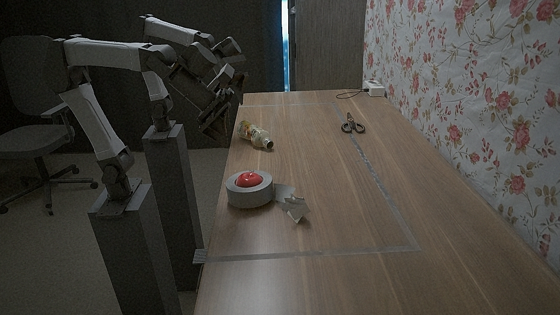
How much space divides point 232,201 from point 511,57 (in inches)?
31.83

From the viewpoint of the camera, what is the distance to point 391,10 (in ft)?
5.258

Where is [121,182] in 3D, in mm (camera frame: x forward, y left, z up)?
(1008, 451, -72)

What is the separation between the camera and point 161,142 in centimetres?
143.8

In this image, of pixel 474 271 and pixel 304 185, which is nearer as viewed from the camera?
pixel 474 271

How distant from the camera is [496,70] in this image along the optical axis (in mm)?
947

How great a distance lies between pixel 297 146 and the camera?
1.311 m

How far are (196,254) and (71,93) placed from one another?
0.910m

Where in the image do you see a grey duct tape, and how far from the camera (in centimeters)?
(299, 209), 89.9 centimeters

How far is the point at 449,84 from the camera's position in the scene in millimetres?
1170

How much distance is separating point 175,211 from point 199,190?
1.095m

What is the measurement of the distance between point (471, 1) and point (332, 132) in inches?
24.63

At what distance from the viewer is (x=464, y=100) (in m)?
1.095

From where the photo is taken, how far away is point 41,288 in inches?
73.89

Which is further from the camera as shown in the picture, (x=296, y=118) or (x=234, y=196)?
(x=296, y=118)

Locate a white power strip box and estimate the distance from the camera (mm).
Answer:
(376, 87), 1778 mm

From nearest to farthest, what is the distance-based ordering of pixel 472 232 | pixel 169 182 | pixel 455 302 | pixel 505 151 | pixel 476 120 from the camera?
pixel 455 302, pixel 472 232, pixel 505 151, pixel 476 120, pixel 169 182

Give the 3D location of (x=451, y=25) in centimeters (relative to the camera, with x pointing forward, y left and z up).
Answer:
(113.9, -55.1, 42.5)

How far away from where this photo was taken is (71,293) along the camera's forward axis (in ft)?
6.038

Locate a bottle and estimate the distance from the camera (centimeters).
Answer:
(264, 140), 127.4 centimeters
